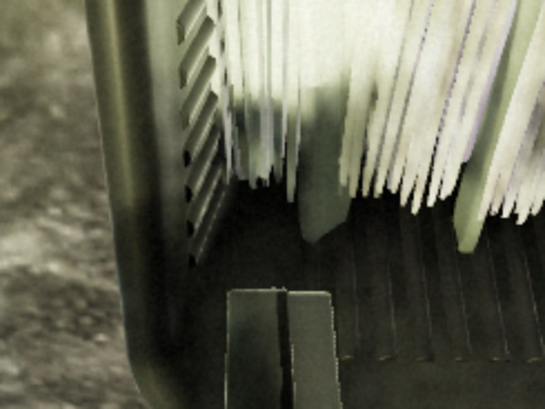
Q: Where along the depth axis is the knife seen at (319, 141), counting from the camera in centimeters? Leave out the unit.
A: 16.4
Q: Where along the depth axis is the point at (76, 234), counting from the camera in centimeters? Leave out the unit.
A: 22.6
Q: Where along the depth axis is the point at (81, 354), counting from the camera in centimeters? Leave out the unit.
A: 25.2
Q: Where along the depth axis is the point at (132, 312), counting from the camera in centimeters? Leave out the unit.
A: 14.2
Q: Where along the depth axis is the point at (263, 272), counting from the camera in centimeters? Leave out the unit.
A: 18.3
